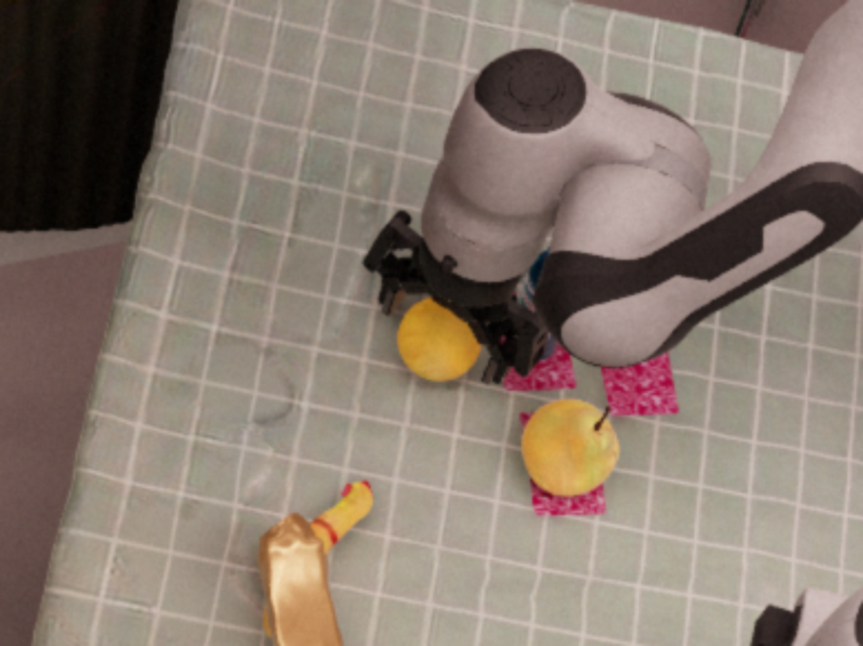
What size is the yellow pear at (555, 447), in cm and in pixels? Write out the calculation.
Physical span ~ 7.3 cm
Opposite edges: (521, 447), (618, 447)
Apparent span = 618 - 521 = 97 px
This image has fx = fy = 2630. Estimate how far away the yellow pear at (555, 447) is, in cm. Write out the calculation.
Depth = focal length * physical span / apparent span = 2630 * 7.3 / 97 = 197.9 cm
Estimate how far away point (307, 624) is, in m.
1.82
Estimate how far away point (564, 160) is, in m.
1.71
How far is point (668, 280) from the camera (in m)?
1.66
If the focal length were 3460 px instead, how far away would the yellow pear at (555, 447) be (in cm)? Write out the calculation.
Depth = focal length * physical span / apparent span = 3460 * 7.3 / 97 = 260.4 cm
